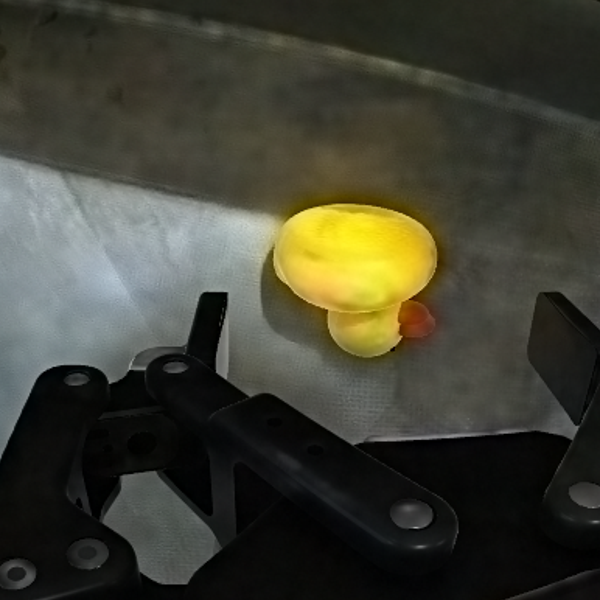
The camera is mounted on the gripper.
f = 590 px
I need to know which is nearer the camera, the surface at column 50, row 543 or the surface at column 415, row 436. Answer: The surface at column 50, row 543.
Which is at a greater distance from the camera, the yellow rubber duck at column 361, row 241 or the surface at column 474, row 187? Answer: The surface at column 474, row 187.
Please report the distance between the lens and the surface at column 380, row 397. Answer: ~309 millimeters.
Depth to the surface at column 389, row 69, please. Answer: ~272 millimeters.
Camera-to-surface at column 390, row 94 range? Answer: ~275 millimeters.
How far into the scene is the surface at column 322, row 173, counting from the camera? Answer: ~282 millimeters.
